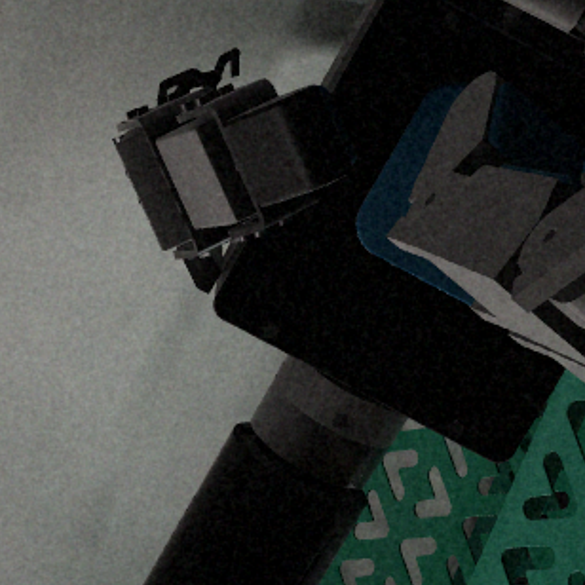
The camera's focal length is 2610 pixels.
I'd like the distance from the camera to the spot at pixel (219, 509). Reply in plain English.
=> Around 78.5 cm.
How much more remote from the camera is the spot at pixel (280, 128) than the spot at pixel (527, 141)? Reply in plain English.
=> 14.9 cm, approximately.
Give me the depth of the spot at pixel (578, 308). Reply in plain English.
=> 43.5 cm.
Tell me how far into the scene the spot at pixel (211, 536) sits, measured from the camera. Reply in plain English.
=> Around 78.5 cm.
